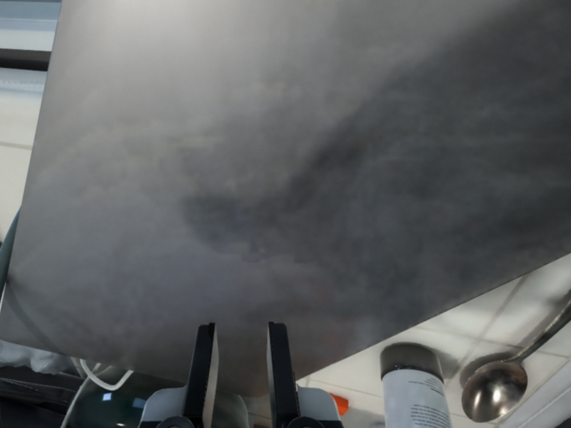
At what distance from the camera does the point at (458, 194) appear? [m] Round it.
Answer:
0.14 m
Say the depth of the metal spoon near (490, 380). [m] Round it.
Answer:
0.26 m
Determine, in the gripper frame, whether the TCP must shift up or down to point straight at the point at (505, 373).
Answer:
down
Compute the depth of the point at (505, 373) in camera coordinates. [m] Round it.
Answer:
0.25 m
